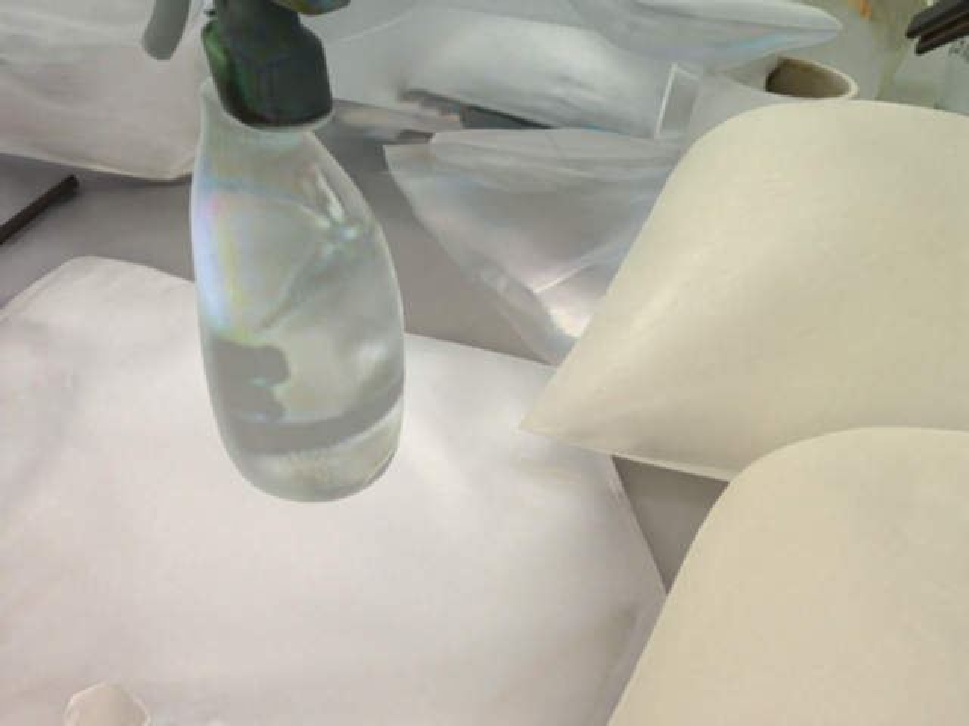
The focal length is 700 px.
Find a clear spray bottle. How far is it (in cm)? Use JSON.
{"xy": [267, 263], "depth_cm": 20.2}
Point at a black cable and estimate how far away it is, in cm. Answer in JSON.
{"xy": [12, 227], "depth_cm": 40.8}
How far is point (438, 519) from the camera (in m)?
0.273
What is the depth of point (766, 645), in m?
0.160
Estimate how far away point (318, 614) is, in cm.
24.0
